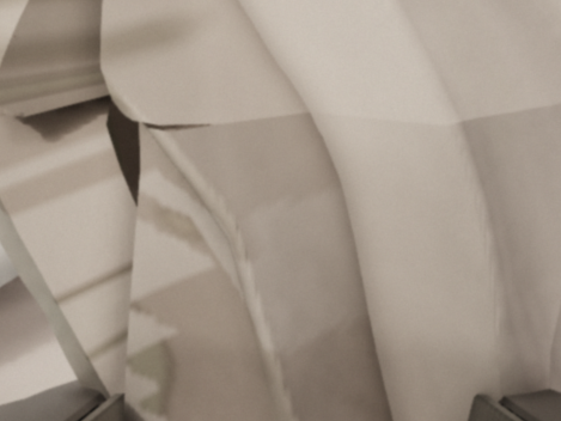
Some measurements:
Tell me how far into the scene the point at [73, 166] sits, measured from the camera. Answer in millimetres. The point at [73, 166] sits about 150mm away.
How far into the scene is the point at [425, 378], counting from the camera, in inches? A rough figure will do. 6in, roughly.
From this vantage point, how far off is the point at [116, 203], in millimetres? Roughly 152mm from the viewpoint.
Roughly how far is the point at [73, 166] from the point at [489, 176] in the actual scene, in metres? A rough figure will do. About 0.04m, straight-line.
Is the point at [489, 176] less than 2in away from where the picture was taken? No.
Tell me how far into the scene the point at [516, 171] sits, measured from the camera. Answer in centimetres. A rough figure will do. Somewhere near 14cm.
